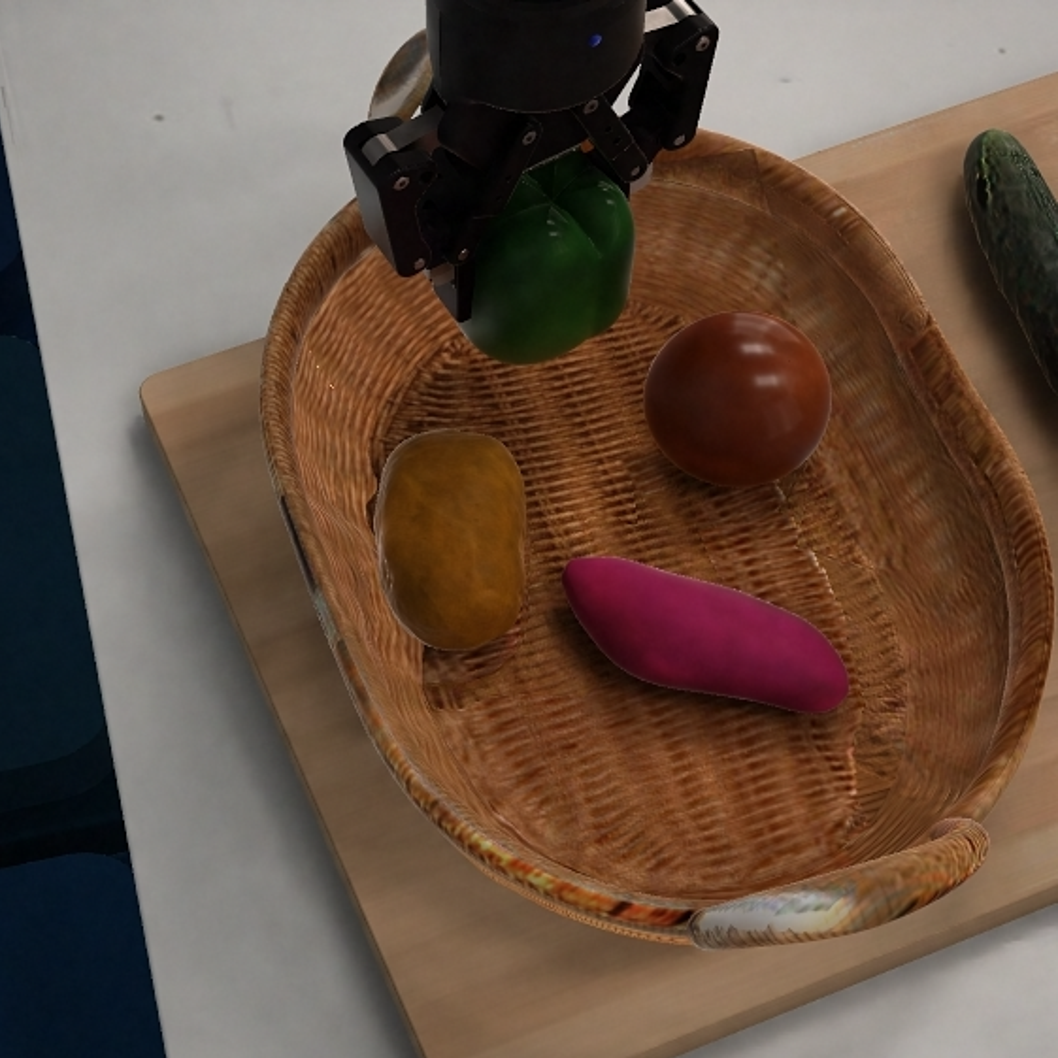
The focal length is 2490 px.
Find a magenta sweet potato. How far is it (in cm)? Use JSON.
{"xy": [798, 664], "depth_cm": 92.5}
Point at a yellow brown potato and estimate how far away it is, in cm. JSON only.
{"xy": [468, 595], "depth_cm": 92.7}
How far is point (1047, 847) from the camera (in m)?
0.924
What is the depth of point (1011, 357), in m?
1.045
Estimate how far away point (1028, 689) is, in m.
0.872
